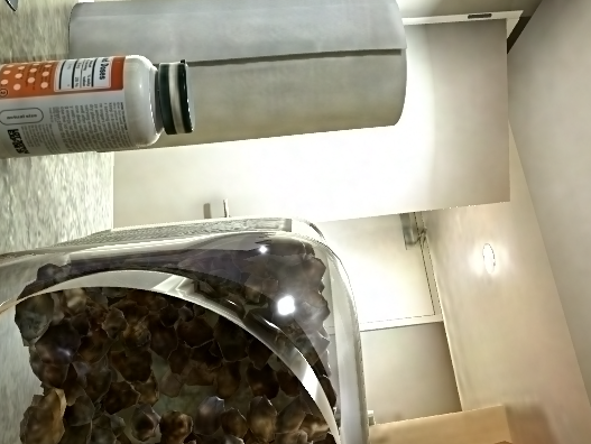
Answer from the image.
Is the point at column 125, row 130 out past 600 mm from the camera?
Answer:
No
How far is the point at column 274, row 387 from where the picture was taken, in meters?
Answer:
0.273
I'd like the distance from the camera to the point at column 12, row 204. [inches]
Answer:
13.8
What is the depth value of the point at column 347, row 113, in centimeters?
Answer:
53.2
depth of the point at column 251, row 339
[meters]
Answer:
0.267
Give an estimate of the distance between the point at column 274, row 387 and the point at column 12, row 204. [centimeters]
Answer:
18.9
